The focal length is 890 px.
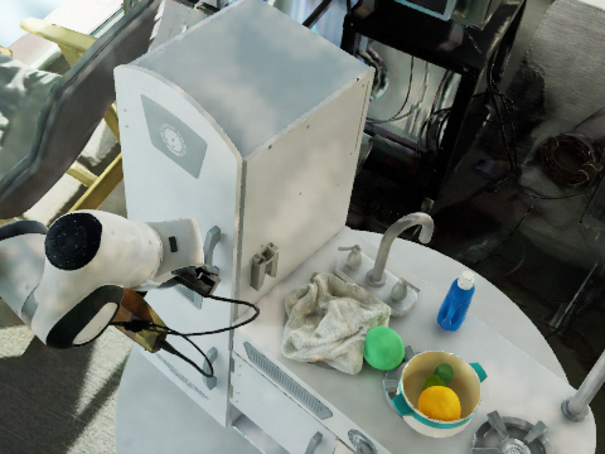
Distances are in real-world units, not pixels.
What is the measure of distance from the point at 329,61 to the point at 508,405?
61.7cm

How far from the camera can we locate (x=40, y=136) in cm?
221.6

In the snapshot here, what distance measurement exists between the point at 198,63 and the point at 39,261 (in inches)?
16.03

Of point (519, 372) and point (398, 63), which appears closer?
point (519, 372)

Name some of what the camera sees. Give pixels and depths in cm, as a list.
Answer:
- yellow-orange toy (446, 402): 130.8 cm
- blue bottle (455, 303): 143.7 cm
- crumpled cloth (314, 317): 150.3 cm

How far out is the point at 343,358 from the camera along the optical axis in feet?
4.654

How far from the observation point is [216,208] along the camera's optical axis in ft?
4.241

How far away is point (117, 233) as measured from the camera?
103.3 centimetres

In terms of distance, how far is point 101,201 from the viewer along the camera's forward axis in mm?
2964

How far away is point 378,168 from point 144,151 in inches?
74.55

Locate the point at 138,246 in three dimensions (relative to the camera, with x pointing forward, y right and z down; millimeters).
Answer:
(1070, -198, 24)

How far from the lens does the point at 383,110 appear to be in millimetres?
3111

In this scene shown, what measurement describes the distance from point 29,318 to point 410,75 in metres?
2.104

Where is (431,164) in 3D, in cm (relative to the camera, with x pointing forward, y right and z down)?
(319.6, 46.7, -22.5)

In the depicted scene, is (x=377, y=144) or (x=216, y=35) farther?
(x=377, y=144)

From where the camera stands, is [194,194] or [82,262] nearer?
[82,262]

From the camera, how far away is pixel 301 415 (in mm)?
1505

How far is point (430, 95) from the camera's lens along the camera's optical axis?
296.5 cm
